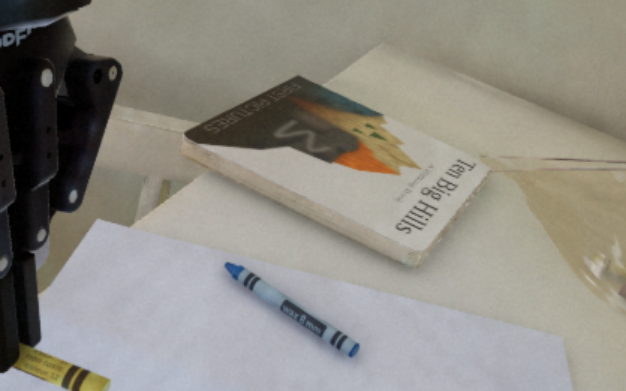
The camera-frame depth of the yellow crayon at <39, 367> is 325 millimetres.
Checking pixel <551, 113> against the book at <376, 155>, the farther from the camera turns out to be pixel <551, 113>.
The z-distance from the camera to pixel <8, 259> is 303 millimetres.
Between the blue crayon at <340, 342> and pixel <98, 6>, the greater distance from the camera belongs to pixel <98, 6>.
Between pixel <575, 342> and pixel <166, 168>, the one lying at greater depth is pixel <166, 168>.
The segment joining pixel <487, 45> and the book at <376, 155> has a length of 272 millimetres.
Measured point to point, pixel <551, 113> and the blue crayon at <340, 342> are 463 millimetres apart.
